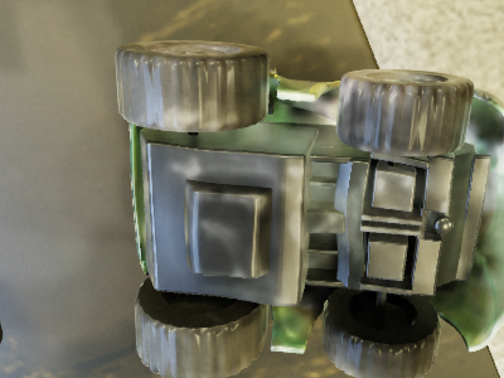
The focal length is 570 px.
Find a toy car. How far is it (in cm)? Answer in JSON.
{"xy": [442, 189], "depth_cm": 10.8}
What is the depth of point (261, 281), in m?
0.111
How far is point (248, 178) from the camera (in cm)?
10.5
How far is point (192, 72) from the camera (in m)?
0.093
